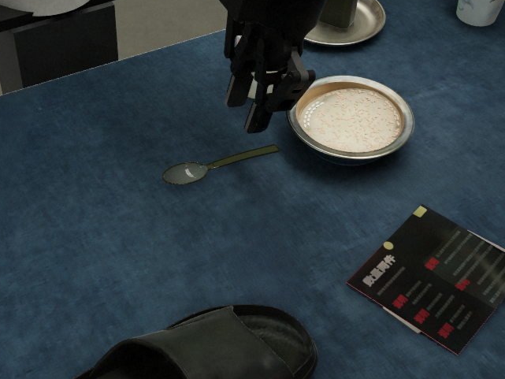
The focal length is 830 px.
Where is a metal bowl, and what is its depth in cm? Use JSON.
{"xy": [320, 86], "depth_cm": 93.3}
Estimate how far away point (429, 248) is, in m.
0.813
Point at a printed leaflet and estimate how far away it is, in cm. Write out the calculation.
Location: (429, 287)
Endpoints: (388, 238), (491, 314)
Size in pixels = √((491 - 388)² + (314 - 238)²) = 128 px
True size ≈ 11.9 cm
Distance from the camera = focal length × true size / size in pixels = 830 × 11.9 / 128 = 77.2 cm
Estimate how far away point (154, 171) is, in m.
0.886
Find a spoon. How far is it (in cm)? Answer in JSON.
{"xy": [195, 172], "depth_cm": 88.4}
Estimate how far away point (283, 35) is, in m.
0.769
